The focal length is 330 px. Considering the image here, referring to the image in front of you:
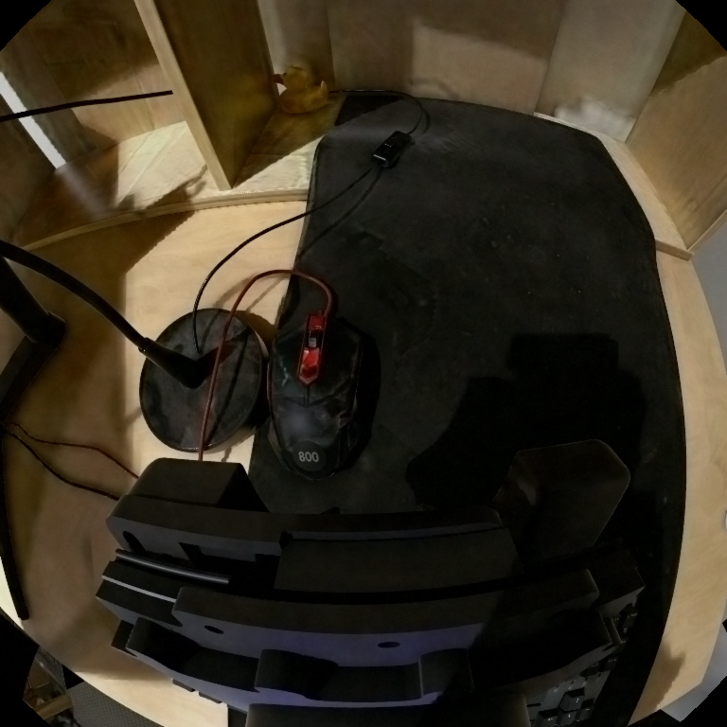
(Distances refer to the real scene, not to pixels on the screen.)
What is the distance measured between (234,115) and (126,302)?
0.236 m

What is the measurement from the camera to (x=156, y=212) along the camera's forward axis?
322 millimetres

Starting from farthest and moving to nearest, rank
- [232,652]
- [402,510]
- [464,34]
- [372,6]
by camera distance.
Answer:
[464,34], [372,6], [402,510], [232,652]

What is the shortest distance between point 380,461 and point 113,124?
2.301 feet

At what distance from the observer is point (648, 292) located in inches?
10.27

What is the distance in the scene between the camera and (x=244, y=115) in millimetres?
294

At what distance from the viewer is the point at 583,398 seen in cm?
23.2

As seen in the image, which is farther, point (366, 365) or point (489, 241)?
point (489, 241)

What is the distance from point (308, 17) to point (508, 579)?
1.926ft

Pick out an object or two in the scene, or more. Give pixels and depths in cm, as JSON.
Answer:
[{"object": "mouse cable", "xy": [211, 391], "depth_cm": 21.0}, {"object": "lamp cord switch", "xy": [385, 150], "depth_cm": 27.4}, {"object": "black computer mouse", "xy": [316, 356], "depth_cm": 21.7}, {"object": "keyboard cable", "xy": [86, 488], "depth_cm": 21.9}]

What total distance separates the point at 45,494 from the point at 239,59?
528mm

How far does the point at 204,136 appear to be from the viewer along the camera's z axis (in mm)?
238

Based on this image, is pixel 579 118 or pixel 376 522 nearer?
pixel 376 522

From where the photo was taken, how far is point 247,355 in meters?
0.235

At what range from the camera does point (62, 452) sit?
0.236m

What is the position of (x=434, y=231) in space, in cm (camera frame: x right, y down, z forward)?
(6.6, -12.2, 28.4)

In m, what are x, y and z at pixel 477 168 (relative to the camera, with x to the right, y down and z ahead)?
(0.117, -0.201, 0.284)

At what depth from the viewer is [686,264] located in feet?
0.923
